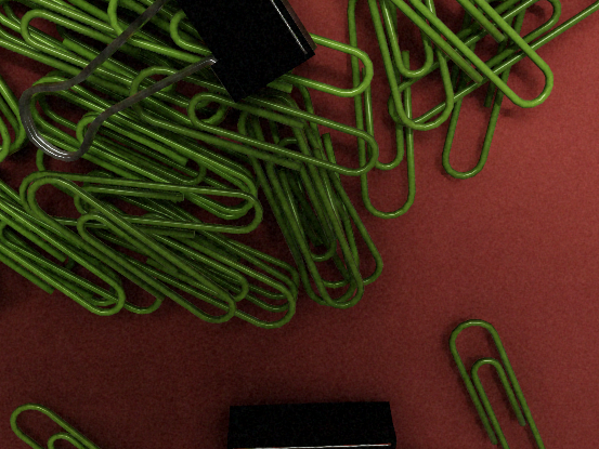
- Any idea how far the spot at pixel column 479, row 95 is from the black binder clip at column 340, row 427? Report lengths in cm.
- The distance is about 5.2 centimetres.
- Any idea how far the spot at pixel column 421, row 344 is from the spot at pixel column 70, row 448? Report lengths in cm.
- The distance is about 5.9 centimetres.
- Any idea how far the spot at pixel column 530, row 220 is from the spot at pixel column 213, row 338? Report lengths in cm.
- The distance is about 4.9 centimetres.
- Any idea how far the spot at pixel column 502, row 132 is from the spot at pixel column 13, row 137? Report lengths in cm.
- The distance is about 6.6 centimetres.
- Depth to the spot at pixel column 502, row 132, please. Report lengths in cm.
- Roughly 10.1 centimetres from the viewpoint.
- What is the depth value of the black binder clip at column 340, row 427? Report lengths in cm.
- Looks like 11.2 centimetres.
